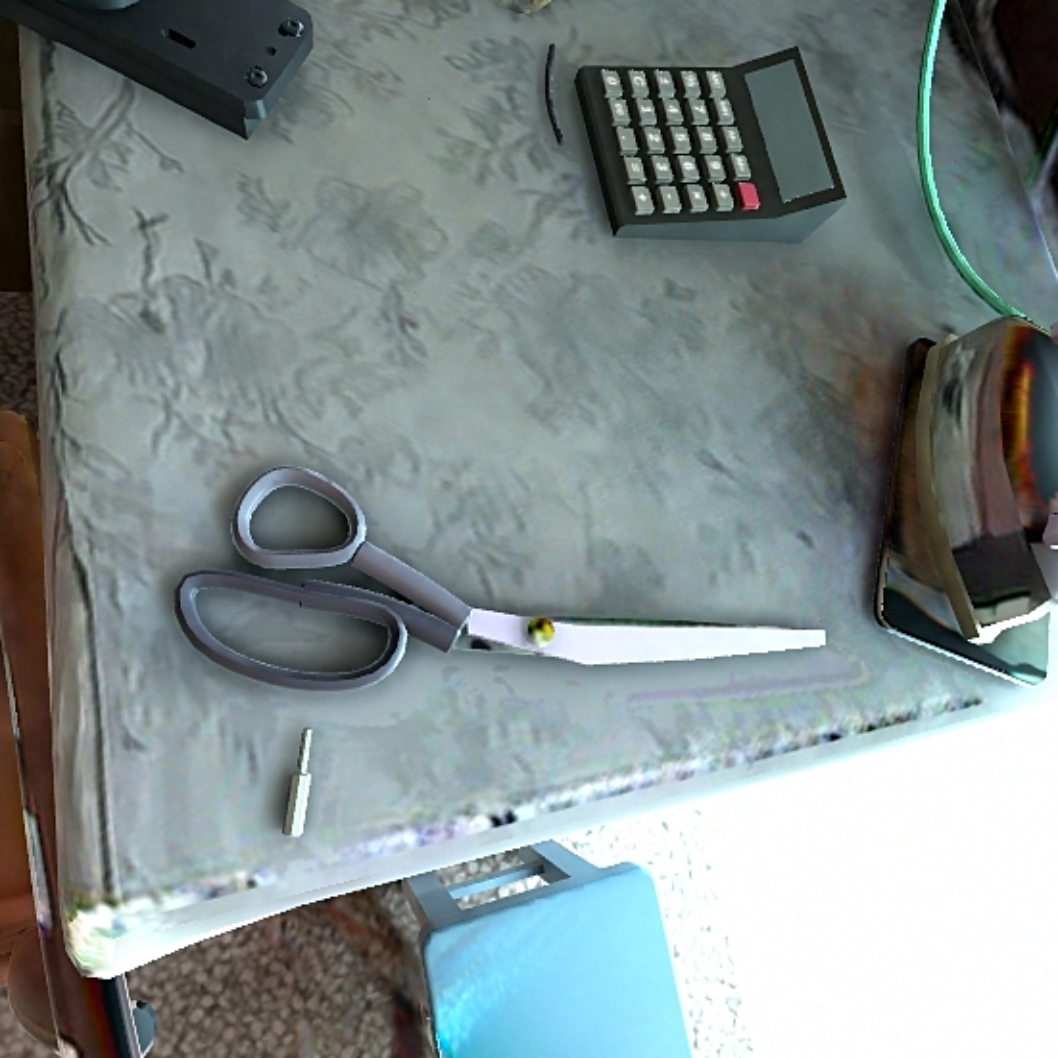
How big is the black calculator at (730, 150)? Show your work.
Actual size ~ 14.9 cm
Endpoints: (595, 163), (829, 142)
Apparent size = sqrt((829 - 595)**2 + (163 - 142)**2) = 235 px
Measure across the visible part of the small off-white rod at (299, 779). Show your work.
Actual size ~ 4.3 cm
Endpoints: (291, 836), (308, 728)
Apparent size = sqrt((308 - 291)**2 + (836 - 728)**2) = 109 px
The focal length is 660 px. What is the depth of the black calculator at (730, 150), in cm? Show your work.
Depth = focal length * actual size / apparent size = 660 * 14.9 / 235 = 41.8 cm
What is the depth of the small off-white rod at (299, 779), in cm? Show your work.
Depth = focal length * actual size / apparent size = 660 * 4.3 / 109 = 26.0 cm
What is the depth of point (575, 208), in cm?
39.0
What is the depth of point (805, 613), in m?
0.373
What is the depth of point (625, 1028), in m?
0.700
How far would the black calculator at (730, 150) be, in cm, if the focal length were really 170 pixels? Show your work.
Depth = focal length * actual size / apparent size = 170 * 14.9 / 235 = 10.8 cm
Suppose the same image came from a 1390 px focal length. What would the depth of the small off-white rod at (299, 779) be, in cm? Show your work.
Depth = focal length * actual size / apparent size = 1390 * 4.3 / 109 = 54.8 cm
